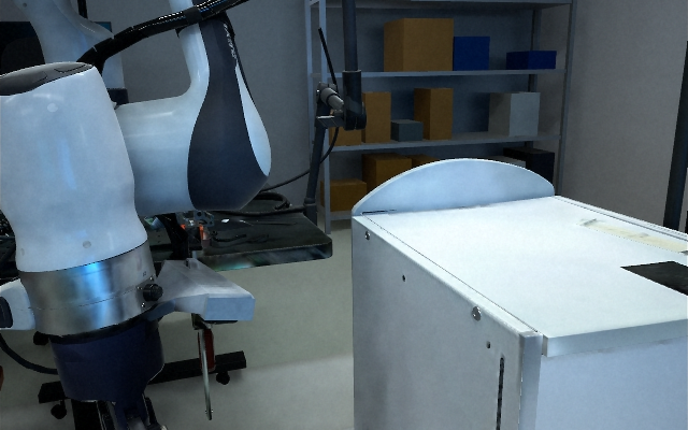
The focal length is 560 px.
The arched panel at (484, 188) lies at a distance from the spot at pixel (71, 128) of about 0.425 m.
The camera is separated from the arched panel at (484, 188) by 0.622 m.
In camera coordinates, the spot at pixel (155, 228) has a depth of 0.755 m.
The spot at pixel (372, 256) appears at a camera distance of 0.529 m.
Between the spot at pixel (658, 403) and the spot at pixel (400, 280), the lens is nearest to the spot at pixel (658, 403).
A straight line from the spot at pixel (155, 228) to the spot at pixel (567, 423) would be 0.583 m long.
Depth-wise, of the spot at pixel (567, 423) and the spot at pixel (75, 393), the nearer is the spot at pixel (567, 423).
